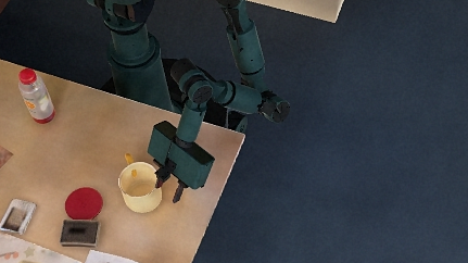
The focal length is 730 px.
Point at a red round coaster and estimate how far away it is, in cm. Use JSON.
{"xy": [92, 201], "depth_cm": 180.5}
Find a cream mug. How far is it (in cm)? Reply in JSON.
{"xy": [141, 189], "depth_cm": 182.0}
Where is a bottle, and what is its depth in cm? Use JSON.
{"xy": [30, 96], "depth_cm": 182.1}
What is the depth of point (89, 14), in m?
3.135
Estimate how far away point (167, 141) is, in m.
1.590
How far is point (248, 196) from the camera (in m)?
2.643
